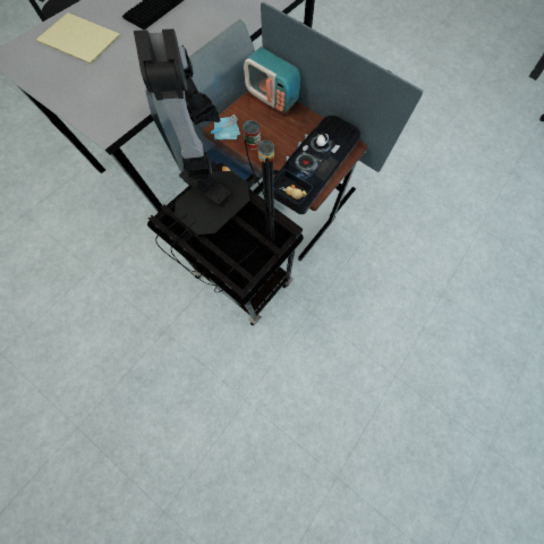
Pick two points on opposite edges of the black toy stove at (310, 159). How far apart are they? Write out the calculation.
Real size: about 18.3 cm
Edges: (297, 149), (333, 176)
Size in the image = sqrt((333 - 297)^2 + (176 - 149)^2) = 45 px
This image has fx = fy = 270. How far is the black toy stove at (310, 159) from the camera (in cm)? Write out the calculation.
Distance = focal length * real size / size in the image = 270 * 18.3 / 45 = 109.8 cm
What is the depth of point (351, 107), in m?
1.075
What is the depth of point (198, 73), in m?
1.104
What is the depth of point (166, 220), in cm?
102.8
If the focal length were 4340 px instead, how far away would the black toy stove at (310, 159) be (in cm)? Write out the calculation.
Distance = focal length * real size / size in the image = 4340 * 18.3 / 45 = 1764.9 cm
